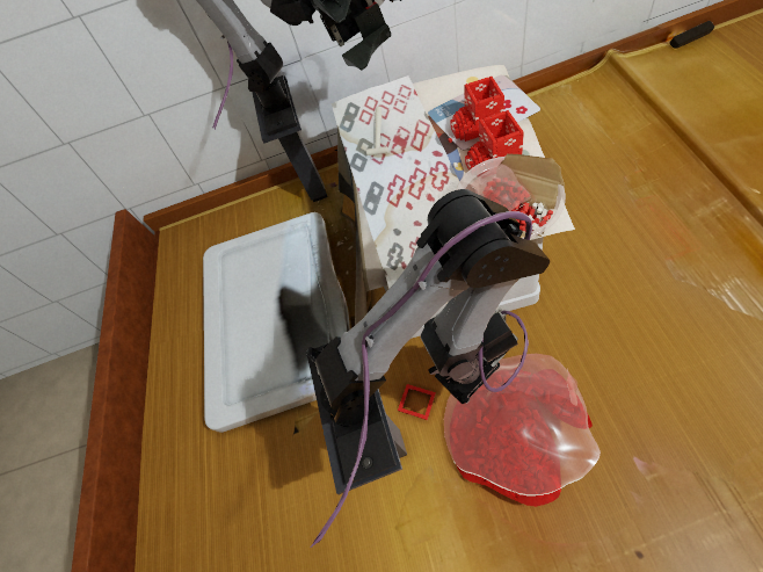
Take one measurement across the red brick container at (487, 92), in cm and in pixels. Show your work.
True size: about 13.2 cm
Edge pixels: (452, 130), (497, 83)
Size in pixels = sqrt((497 - 452)^2 + (130 - 83)^2) = 65 px
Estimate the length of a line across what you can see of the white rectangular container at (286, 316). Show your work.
True size: about 38.1 cm
Edge pixels: (204, 339), (345, 301)
Size in pixels = sqrt((345 - 204)^2 + (339 - 301)^2) = 146 px
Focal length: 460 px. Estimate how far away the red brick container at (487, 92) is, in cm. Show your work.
Depth = focal length * true size / size in pixels = 460 * 13.2 / 65 = 93.4 cm
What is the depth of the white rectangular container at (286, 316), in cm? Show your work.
Depth = focal length * true size / size in pixels = 460 * 38.1 / 146 = 120.0 cm
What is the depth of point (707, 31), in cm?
152.1
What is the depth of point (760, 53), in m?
1.452
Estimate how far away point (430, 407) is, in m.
1.015
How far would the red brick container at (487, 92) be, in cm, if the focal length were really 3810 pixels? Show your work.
Depth = focal length * true size / size in pixels = 3810 * 13.2 / 65 = 773.7 cm
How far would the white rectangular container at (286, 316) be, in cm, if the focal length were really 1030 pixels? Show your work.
Depth = focal length * true size / size in pixels = 1030 * 38.1 / 146 = 268.8 cm
